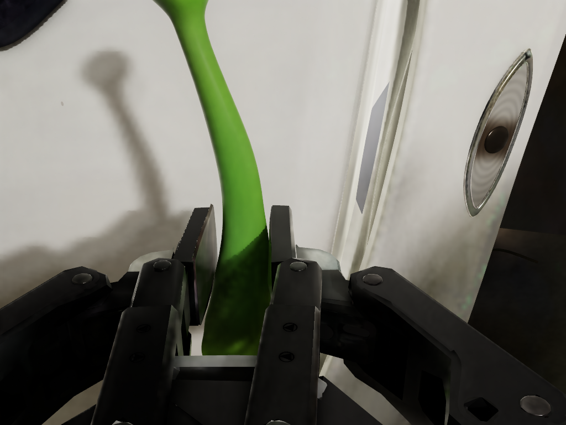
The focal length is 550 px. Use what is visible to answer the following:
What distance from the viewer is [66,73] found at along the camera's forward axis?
0.835 ft

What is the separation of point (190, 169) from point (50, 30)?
88 mm

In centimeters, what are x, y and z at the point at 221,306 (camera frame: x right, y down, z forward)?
(-2.0, 3.1, 18.3)

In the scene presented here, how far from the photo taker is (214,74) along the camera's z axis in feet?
0.49

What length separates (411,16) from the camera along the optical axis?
277mm

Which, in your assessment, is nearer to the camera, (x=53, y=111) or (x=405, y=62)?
(x=53, y=111)

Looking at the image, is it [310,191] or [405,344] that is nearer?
[405,344]

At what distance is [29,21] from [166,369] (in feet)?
0.63

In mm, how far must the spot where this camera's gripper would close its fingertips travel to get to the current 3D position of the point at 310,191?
102

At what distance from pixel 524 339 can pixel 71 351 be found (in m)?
1.52

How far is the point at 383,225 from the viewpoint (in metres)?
0.31

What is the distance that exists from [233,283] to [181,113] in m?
0.12

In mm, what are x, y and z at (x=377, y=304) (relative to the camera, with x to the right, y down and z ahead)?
(22, 21, 127)

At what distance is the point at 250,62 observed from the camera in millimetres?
252

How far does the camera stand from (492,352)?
110mm

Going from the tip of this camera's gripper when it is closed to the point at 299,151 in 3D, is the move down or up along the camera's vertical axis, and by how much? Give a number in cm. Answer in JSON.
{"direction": "up", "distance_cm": 3.7}

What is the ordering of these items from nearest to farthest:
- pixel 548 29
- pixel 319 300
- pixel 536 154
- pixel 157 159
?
pixel 319 300
pixel 157 159
pixel 548 29
pixel 536 154

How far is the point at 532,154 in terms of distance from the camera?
1.23 metres

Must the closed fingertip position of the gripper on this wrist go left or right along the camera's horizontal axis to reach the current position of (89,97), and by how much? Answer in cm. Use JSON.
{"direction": "left", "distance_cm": 7.7}

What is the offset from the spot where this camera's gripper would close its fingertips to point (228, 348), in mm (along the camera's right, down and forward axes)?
(-6, 41, 8)

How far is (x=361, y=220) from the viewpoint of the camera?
33.1cm

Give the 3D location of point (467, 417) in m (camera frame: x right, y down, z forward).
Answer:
(0.032, 0.035, 0.095)

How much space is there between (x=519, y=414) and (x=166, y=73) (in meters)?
0.21

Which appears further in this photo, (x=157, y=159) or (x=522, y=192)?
(x=522, y=192)

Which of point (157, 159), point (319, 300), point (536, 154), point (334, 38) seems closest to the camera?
point (319, 300)

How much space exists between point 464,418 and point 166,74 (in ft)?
0.68

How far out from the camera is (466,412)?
96 millimetres
